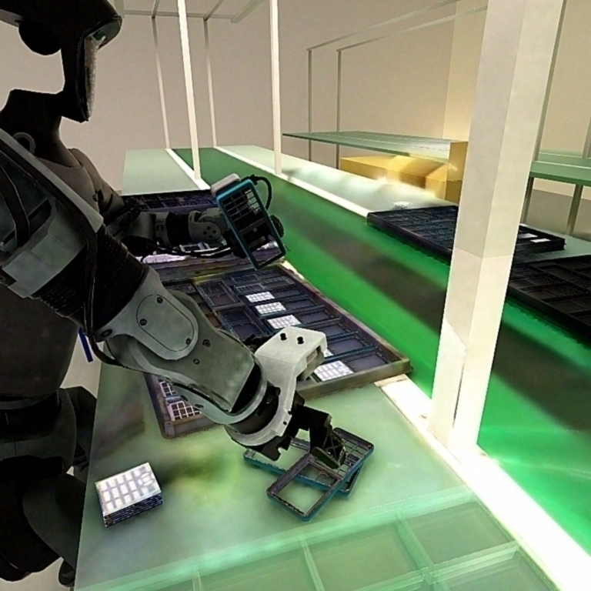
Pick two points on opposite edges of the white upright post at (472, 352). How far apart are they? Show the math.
True span: about 5.9 cm
Edge pixels: (438, 347), (493, 355)
Apparent span = sqrt((493 - 438)^2 + (355 - 347)^2) = 56 px
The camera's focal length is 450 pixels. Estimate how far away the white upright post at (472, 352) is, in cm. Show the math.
Distance = focal length * true span / apparent span = 450 * 5.9 / 56 = 47.4 cm
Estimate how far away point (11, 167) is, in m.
0.235
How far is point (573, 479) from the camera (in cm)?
50.2
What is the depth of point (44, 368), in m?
0.535
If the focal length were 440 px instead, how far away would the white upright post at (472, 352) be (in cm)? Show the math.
Distance = focal length * true span / apparent span = 440 * 5.9 / 56 = 46.4 cm
